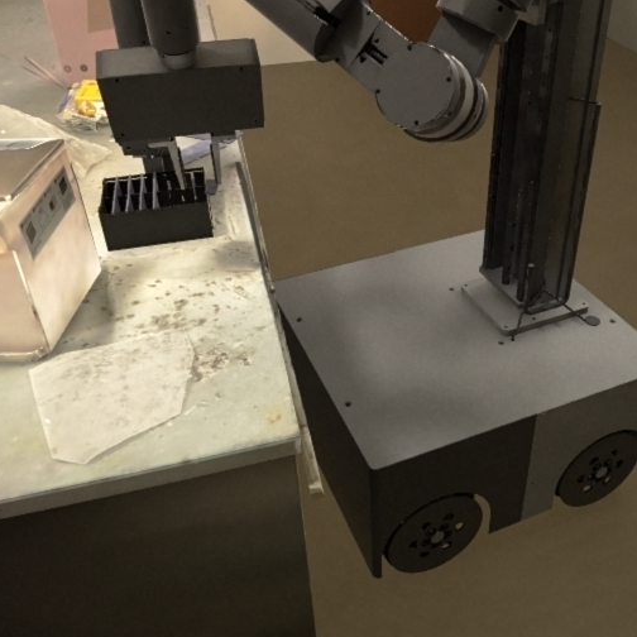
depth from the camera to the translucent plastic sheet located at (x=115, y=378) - 69.5 cm
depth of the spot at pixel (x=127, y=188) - 97.7 cm
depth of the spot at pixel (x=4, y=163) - 73.4 cm
